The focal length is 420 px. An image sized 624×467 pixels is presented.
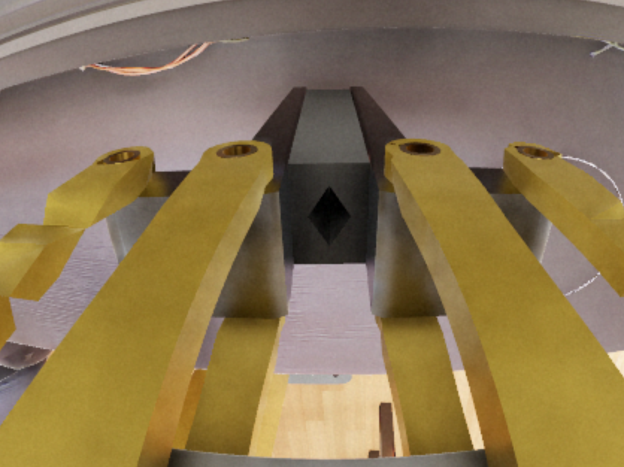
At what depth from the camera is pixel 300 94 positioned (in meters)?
0.12

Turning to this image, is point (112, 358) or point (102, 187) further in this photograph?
point (102, 187)

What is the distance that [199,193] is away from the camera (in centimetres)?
4.5

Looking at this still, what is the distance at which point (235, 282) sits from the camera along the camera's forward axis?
6.3 cm

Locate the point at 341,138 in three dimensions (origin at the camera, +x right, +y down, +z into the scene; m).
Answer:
(0.006, -0.019, 0.080)

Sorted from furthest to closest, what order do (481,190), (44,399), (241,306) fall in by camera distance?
(241,306), (481,190), (44,399)

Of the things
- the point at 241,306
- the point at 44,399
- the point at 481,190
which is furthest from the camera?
the point at 241,306

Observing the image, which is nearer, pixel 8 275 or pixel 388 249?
pixel 8 275

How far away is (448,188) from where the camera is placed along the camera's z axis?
4.4 cm

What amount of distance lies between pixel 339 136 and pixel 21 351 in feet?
3.63

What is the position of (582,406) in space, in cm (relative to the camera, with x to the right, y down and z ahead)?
(1.5, 1.0, 1.9)

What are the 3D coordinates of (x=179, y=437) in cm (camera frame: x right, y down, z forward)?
(-21.5, 33.6, 60.2)

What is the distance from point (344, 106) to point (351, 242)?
4.5cm

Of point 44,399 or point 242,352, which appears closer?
point 44,399

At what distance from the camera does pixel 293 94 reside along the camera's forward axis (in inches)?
4.52

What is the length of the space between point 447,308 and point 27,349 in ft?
3.73

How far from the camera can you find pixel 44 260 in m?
0.04

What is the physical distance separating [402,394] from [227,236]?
33 millimetres

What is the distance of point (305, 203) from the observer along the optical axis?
7.1 centimetres

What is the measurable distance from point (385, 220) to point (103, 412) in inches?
1.76

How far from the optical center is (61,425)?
0.062 feet

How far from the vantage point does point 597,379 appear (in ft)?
0.07

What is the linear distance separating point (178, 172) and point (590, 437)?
63 mm
